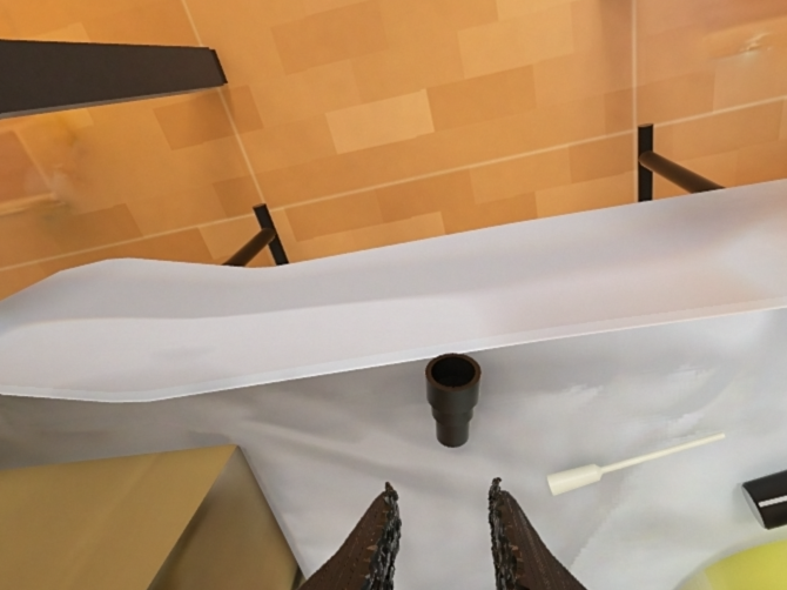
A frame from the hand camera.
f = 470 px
Q1. TCP to the black stepped cylinder at (461, 396), side/vertical/depth components? Tell me briefly.
A1. 0.2 in right, 0.9 in up and 0.8 in forward in the hand's frame.

Q2. Which direction along each gripper axis, and how far, to get the fingertips on point (33, 530)? Tell me briefly.
A2. Looks like 5.3 in left, 0.9 in down and 0.3 in forward.

Q3. How close are the fingertips to the cream-white rod at (572, 475), distance-wise? Tell me briefly.
A3. About 2.6 in.

